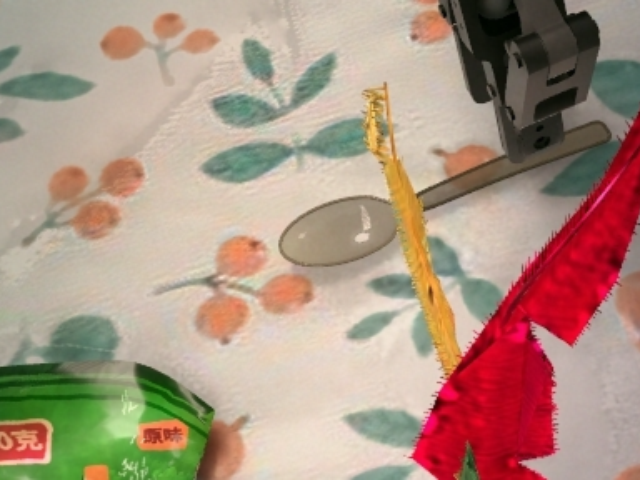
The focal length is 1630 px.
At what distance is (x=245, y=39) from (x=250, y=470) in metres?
0.214

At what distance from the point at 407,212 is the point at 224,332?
0.651 ft

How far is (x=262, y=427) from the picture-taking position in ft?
1.903

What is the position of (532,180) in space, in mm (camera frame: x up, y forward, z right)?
(23, 621, 81)

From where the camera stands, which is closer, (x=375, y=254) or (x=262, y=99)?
(x=375, y=254)

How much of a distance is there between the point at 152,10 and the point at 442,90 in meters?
0.148

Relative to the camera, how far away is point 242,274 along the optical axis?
2.051 feet

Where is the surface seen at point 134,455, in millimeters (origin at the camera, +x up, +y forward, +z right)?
(-74, 557, -64)

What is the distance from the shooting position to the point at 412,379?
578mm

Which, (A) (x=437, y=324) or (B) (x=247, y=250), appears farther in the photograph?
(B) (x=247, y=250)

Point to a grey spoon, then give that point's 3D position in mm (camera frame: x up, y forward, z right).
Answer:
(330, 235), at (2, 624, 4)

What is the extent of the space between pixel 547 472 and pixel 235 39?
25.6 centimetres

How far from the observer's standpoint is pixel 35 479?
560 millimetres

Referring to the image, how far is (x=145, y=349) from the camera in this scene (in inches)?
24.17

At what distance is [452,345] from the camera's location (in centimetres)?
44.3

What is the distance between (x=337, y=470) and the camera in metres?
0.563

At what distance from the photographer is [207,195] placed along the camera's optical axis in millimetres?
654

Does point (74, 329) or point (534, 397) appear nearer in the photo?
point (534, 397)

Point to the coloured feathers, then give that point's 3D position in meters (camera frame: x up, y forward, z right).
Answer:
(514,419), at (-0.048, 0.438, 0.052)
